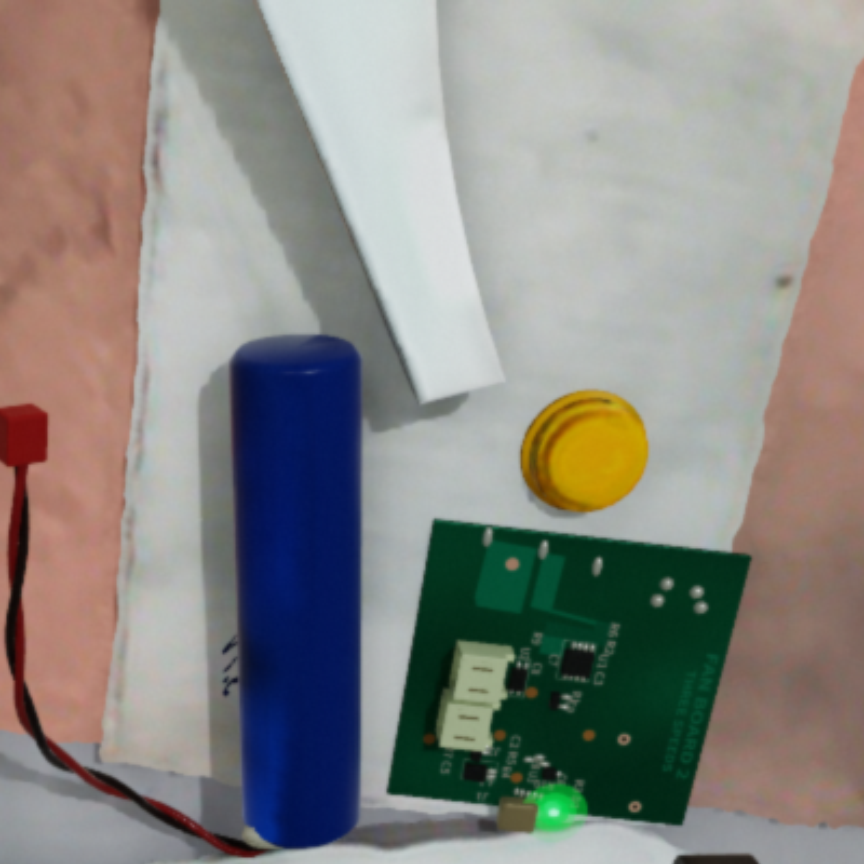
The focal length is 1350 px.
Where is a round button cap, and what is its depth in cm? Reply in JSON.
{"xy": [610, 439], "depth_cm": 19.4}
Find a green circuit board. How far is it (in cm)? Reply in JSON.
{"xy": [500, 687], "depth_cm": 20.5}
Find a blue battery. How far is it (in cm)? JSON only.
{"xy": [305, 731], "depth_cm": 19.5}
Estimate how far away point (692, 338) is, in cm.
19.4
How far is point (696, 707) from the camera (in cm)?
21.2
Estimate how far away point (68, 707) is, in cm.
21.6
